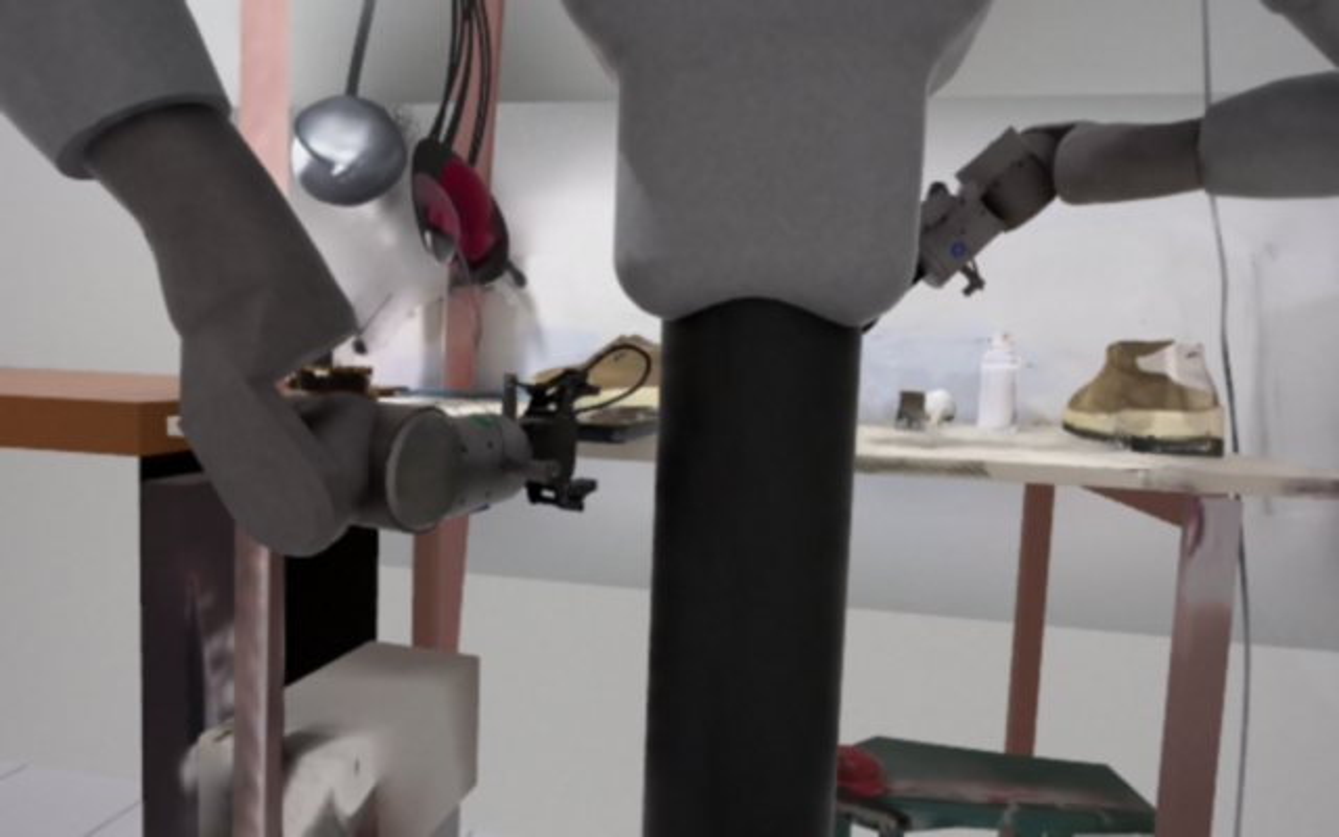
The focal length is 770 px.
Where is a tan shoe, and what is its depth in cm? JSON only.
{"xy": [1153, 404], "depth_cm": 79.4}
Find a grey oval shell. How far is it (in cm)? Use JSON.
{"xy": [337, 160], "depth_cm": 93.9}
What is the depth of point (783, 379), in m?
0.445
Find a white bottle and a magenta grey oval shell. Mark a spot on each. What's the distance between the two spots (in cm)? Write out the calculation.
White bottle: pixel (1001, 411), depth: about 98.8 cm
Magenta grey oval shell: pixel (438, 227), depth: about 103.8 cm
Offset across the image: about 77.3 cm
Depth offset = 103.8 - 98.8 = 5.0 cm
Distance = sqrt(offset across the image^2 + depth offset^2) = sqrt(77.3^2 + 5.0^2) = 77.5 cm
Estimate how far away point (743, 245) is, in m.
0.431
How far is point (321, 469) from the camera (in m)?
0.315
